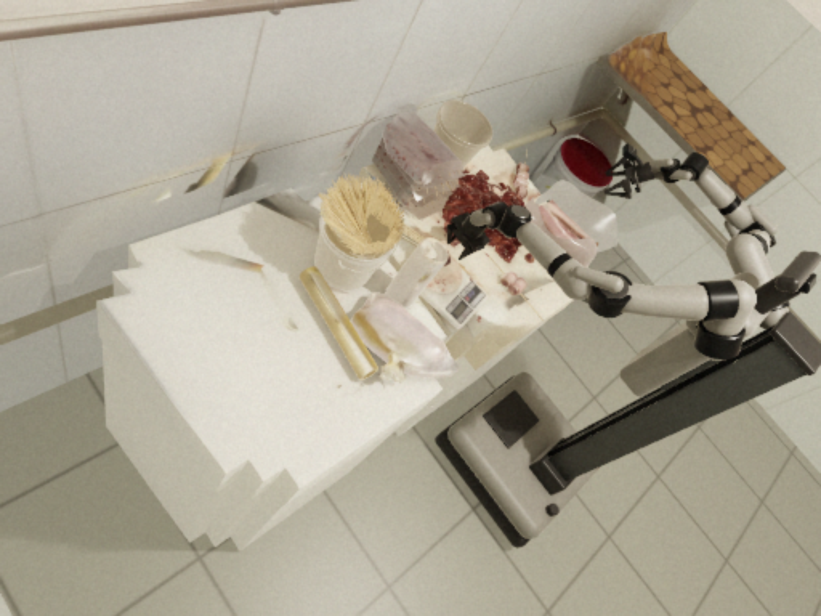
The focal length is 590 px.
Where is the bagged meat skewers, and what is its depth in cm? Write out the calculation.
Location: (414, 151)
Edge pixels: (393, 118), (444, 181)
Span in pixels = sqrt((444 - 393)^2 + (181 - 118)^2) = 81 px
True span ≈ 23.4 cm
Distance = focal length * true span / span in pixels = 590 * 23.4 / 81 = 170.4 cm
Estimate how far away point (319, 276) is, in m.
1.437
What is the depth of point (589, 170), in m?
2.990
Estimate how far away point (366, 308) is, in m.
1.454
